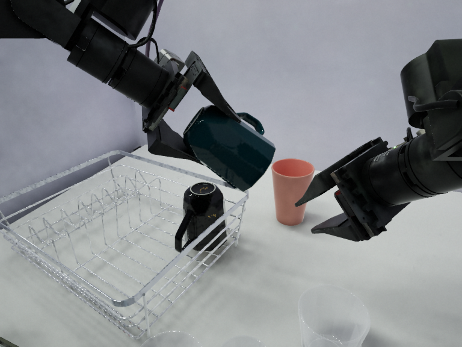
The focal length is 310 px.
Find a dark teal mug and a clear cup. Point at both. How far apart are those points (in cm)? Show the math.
Dark teal mug: pixel (249, 162), depth ≈ 40.2 cm
Clear cup: pixel (323, 313), depth ≈ 42.9 cm
Offset across the image ≈ 23.4 cm
Depth offset = 42.9 - 40.2 = 2.7 cm
Total distance = sqrt(offset across the image^2 + depth offset^2) = sqrt(23.4^2 + 2.7^2) = 23.6 cm
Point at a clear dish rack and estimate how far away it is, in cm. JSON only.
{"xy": [128, 301], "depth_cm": 36.9}
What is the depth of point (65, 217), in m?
0.688
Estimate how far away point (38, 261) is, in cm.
52.0
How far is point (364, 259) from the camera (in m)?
0.577
